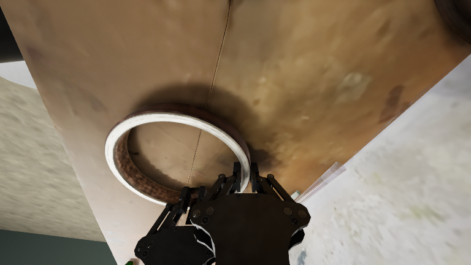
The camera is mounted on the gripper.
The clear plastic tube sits 4.4 in from the gripper's fingertips.
